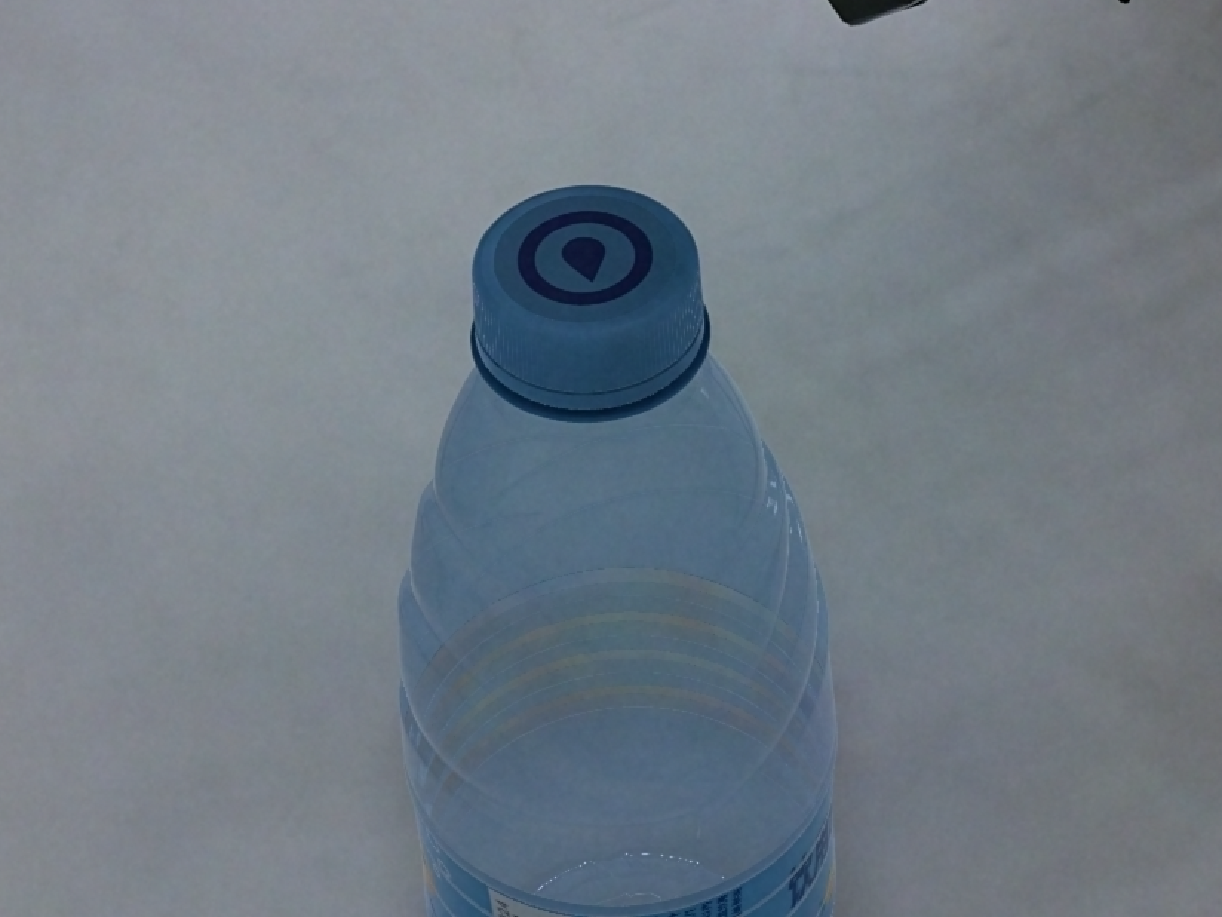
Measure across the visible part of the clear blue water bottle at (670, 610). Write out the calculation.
Physical size ≈ 6.2 cm
Edges: (397, 610), (827, 610)
Apparent size = 827 - 397 = 430 px
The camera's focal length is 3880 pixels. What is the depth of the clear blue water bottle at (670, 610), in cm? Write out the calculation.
Depth = focal length · physical size / apparent size = 3880 · 6.2 / 430 = 55.9 cm
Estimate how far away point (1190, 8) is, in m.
0.802
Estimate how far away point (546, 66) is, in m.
0.793
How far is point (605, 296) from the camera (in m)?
0.515
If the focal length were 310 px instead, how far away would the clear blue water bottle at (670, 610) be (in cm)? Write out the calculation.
Depth = focal length · physical size / apparent size = 310 · 6.2 / 430 = 4.5 cm
